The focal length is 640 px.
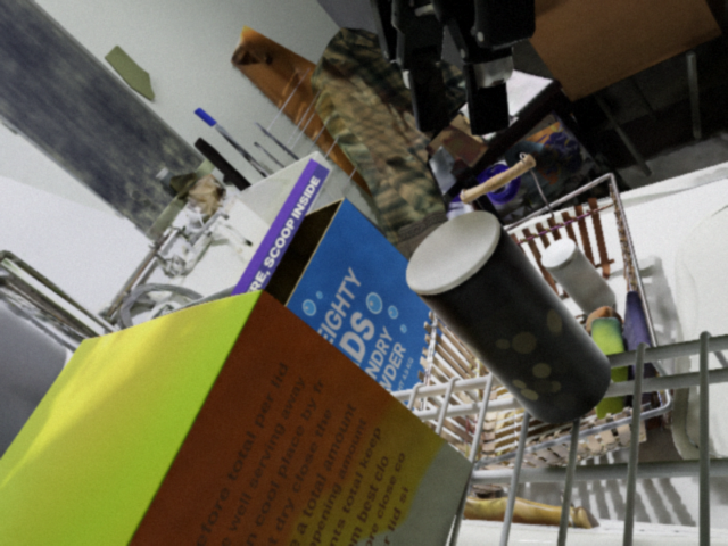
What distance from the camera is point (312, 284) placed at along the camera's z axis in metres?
0.77

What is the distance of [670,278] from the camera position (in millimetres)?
697

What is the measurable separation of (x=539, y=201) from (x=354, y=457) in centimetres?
211.6

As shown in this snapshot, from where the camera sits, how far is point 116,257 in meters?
2.12

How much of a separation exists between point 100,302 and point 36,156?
0.50 m

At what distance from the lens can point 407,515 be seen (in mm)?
260

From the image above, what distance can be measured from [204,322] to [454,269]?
0.10 m

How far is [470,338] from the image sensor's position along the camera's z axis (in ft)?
0.80

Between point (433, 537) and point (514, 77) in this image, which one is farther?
point (514, 77)

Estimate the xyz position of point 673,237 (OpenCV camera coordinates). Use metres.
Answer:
(0.353, -0.041, 0.734)

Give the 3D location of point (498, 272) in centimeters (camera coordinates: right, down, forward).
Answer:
(4.8, 0.0, 22.7)

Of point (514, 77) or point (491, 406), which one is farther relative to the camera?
point (514, 77)

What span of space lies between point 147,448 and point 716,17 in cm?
203.5

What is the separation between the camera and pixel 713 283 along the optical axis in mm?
639

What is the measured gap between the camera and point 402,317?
0.87 m

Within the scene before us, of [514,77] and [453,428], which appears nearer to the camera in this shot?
[453,428]

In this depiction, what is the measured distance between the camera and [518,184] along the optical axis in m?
2.25
